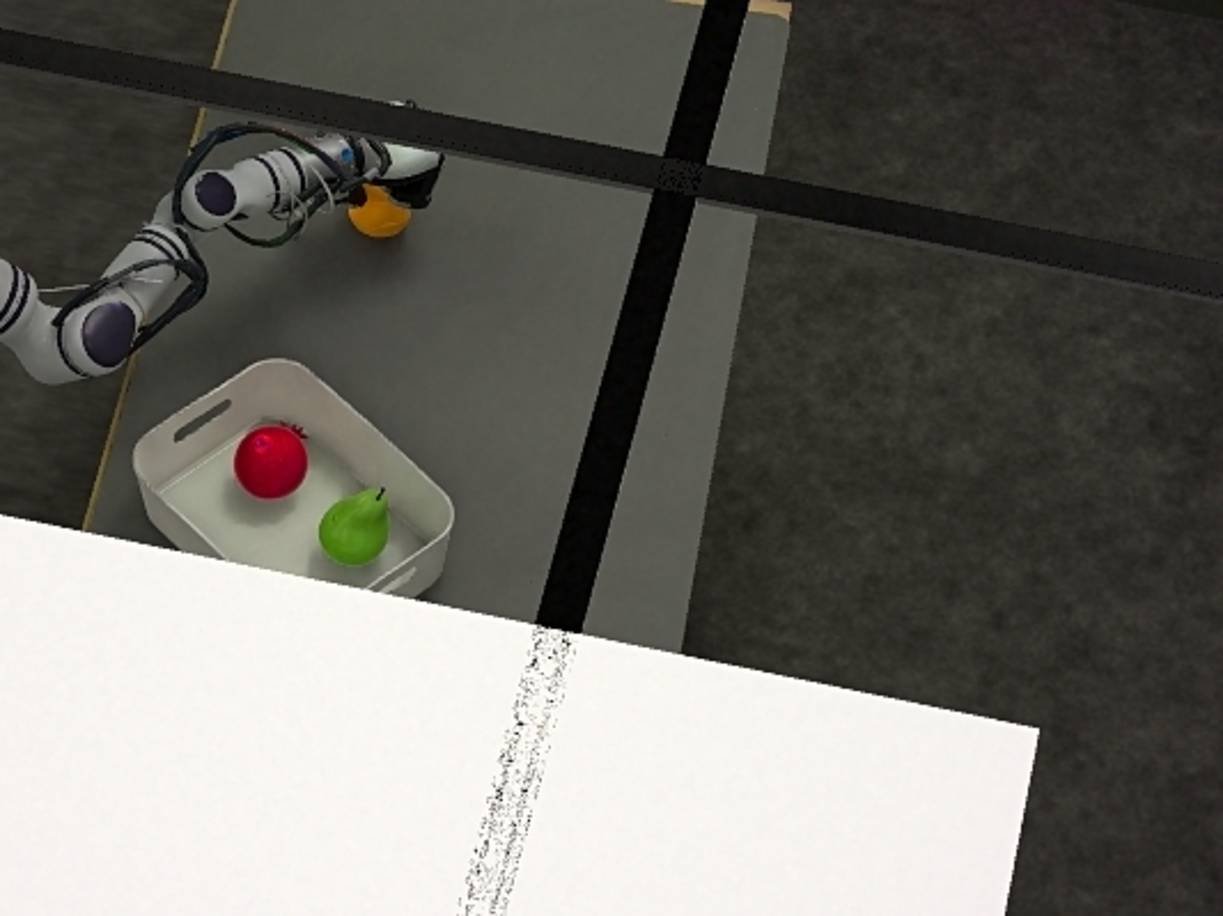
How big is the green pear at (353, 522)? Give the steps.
Physical size ~ 7.1 cm
Edge pixels: (350, 495), (358, 566)
Apparent size = sqrt((358 - 350)**2 + (566 - 495)**2) = 71 px
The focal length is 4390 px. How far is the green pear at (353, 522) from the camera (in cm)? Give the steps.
Distance = focal length * physical size / apparent size = 4390 * 7.1 / 71 = 439.0 cm
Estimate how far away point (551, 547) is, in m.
4.434
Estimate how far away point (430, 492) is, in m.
4.375
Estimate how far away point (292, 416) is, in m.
4.508
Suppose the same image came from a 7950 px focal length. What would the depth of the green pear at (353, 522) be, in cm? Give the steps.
Distance = focal length * physical size / apparent size = 7950 * 7.1 / 71 = 795.0 cm
